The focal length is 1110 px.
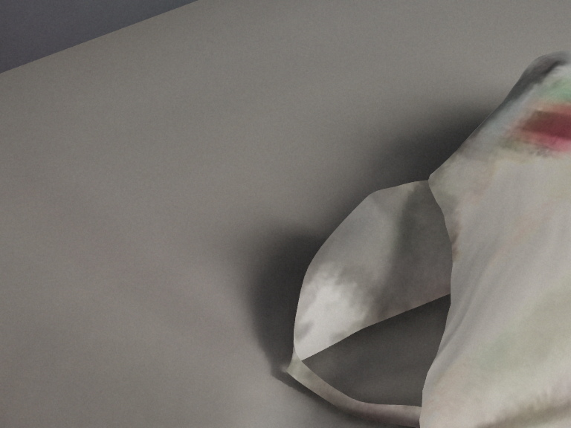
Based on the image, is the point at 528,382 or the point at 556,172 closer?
the point at 528,382

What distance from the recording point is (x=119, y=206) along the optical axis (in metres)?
0.610

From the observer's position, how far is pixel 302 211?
0.595 meters

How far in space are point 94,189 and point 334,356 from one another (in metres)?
0.202

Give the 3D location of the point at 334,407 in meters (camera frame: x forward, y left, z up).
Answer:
(0.465, -0.020, -0.081)

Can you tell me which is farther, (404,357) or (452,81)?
(452,81)

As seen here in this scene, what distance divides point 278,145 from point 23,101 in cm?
18.5

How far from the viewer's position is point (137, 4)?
2.696 feet

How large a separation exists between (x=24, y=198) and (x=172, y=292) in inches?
5.22

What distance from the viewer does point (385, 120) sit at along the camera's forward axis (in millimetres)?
675

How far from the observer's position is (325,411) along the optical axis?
0.463m

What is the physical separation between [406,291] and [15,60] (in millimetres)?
395

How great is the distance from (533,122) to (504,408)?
142 millimetres

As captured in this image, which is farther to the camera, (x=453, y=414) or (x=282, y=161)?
(x=282, y=161)

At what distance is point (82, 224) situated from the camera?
0.597m

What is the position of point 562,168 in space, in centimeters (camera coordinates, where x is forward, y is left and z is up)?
(44.6, -11.1, 1.8)

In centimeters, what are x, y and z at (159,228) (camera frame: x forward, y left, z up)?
(58.9, 6.7, -0.8)

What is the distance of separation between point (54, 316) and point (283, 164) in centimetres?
17.2

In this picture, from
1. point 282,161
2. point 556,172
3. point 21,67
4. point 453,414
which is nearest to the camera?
point 453,414

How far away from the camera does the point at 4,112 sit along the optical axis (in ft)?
2.348

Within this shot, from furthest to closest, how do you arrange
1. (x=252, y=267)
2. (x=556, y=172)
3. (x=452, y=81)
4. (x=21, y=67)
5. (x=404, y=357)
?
(x=21, y=67), (x=452, y=81), (x=252, y=267), (x=404, y=357), (x=556, y=172)

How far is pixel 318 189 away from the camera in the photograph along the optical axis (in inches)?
24.13

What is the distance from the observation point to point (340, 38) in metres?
0.782
